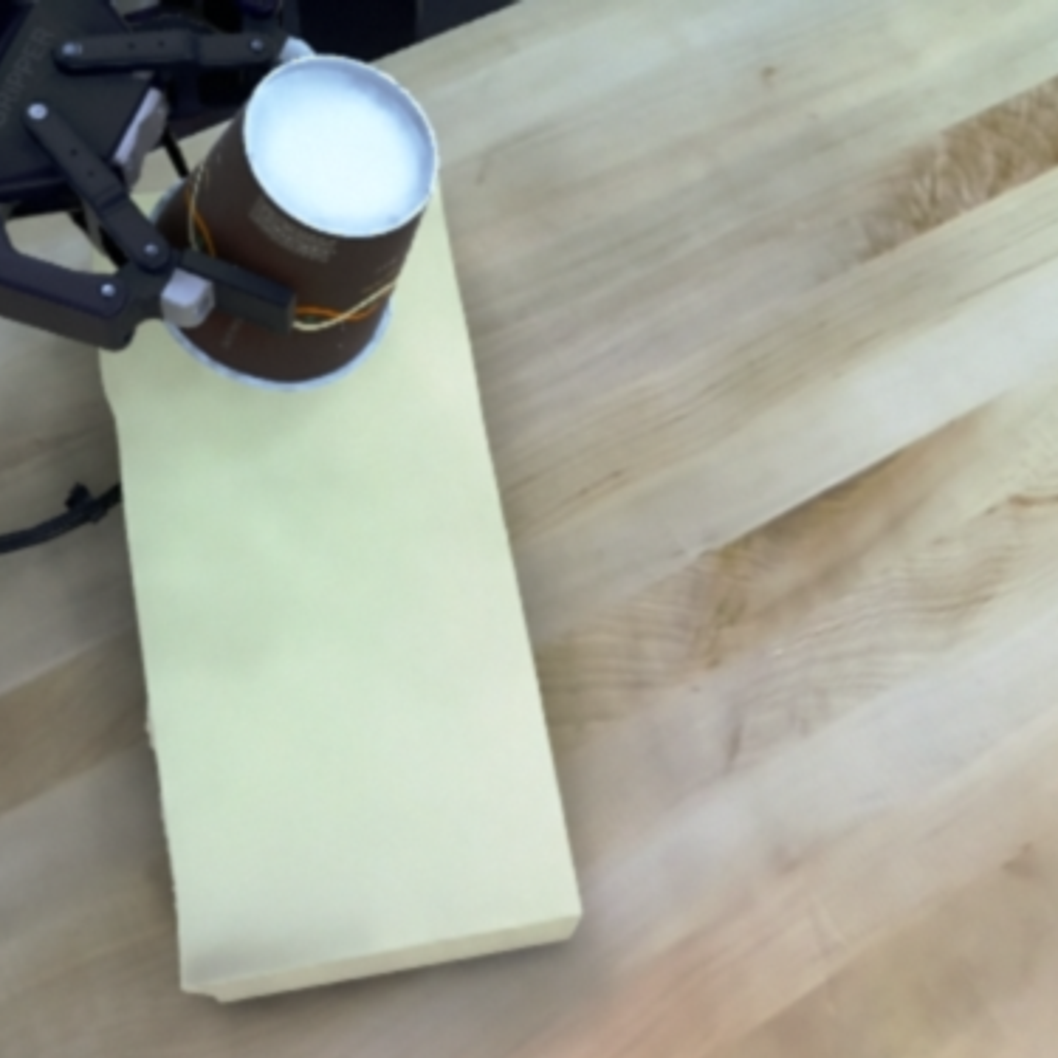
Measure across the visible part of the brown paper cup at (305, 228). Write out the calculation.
True size ≈ 7.9 cm
Edges: (211, 147), (391, 302)
Size in pixels = sqrt((391 - 211)^2 + (302 - 147)^2) = 238 px
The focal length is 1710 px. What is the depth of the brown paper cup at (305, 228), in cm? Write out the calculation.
Distance = focal length * true size / size in pixels = 1710 * 7.9 / 238 = 56.8 cm
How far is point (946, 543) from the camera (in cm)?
72.3
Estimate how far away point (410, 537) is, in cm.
63.6
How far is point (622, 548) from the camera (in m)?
0.700
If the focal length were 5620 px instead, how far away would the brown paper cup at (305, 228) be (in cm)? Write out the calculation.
Distance = focal length * true size / size in pixels = 5620 * 7.9 / 238 = 186.5 cm
